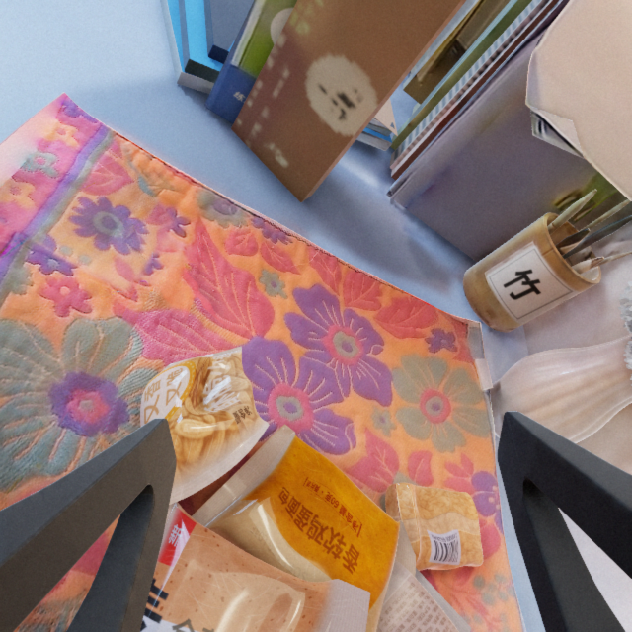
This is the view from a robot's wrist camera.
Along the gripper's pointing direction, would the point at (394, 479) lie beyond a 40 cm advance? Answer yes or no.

No.

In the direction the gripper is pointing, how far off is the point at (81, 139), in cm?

34.0 cm.

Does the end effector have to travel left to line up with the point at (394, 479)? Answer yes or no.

No.

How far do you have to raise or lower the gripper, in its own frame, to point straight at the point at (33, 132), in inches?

0.8 in up.

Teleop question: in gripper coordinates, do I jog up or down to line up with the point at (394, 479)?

Down.

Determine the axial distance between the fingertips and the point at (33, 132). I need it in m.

0.319 m.

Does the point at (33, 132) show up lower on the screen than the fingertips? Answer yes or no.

No.

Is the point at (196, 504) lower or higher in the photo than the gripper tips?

Lower.

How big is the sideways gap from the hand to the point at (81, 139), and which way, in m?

0.204 m to the left.

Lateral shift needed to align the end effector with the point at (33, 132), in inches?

9.1 in to the left.

